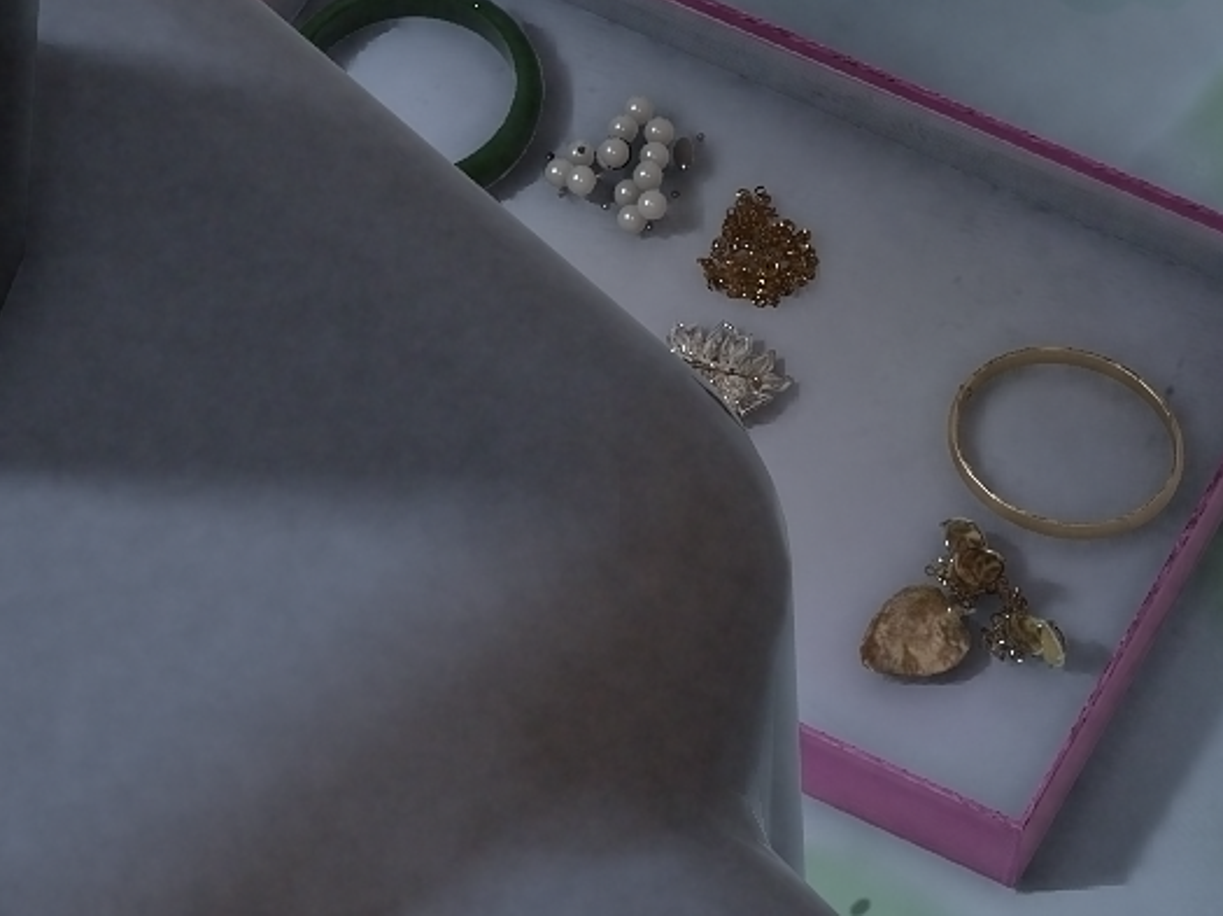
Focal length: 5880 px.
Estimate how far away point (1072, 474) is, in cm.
158.8
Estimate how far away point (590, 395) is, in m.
0.830
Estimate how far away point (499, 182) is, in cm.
164.4
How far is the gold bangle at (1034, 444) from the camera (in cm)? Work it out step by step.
Actual size: about 6.3 cm
Edges: (948, 444), (1182, 444)
Size in pixels = 1182 - 948 = 234 px
Depth = focal length * actual size / size in pixels = 5880 * 6.3 / 234 = 158.3 cm
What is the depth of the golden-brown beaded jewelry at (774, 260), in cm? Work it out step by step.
Actual size: about 2.8 cm
Edges: (722, 230), (806, 279)
Size in pixels = sqrt((806 - 722)^2 + (279 - 230)^2) = 97 px
Depth = focal length * actual size / size in pixels = 5880 * 2.8 / 97 = 169.7 cm
